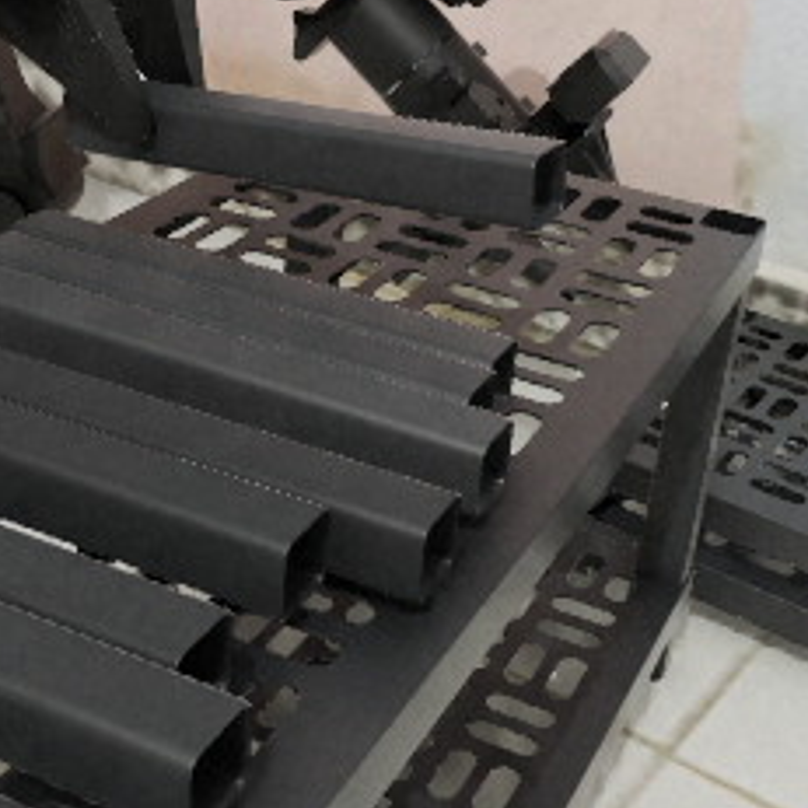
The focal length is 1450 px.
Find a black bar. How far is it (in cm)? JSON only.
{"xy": [330, 141], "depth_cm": 42.8}
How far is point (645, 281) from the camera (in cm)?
54.0
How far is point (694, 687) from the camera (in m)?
0.692
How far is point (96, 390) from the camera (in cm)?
38.0
